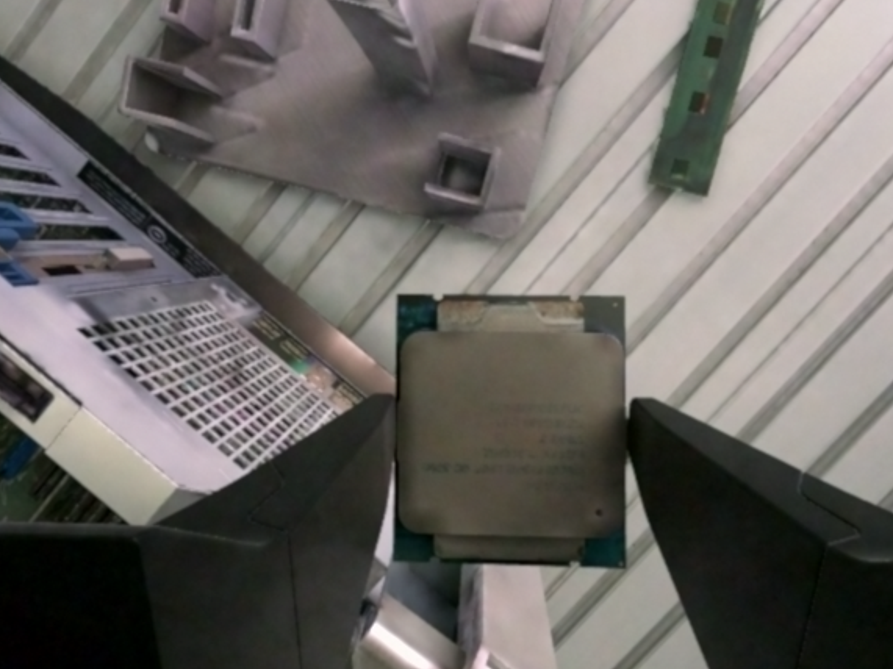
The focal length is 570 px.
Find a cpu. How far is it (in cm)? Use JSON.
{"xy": [538, 488], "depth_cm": 10.7}
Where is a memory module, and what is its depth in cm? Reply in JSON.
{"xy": [707, 44], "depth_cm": 28.7}
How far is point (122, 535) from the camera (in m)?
0.036
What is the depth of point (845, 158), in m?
0.289
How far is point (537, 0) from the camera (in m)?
0.286
